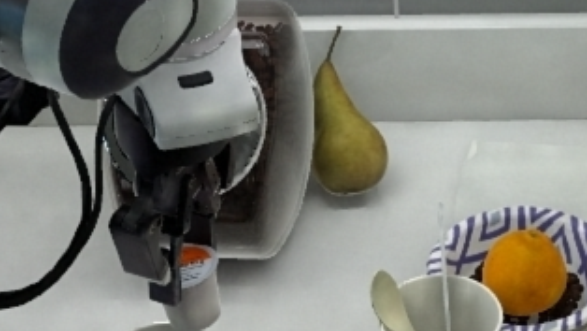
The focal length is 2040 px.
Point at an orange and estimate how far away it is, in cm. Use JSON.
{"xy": [533, 283], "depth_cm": 156.9}
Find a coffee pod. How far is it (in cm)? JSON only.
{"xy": [202, 292], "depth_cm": 138.4}
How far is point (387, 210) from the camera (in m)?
1.72
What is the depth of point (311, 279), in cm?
165.7
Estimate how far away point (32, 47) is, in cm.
113.1
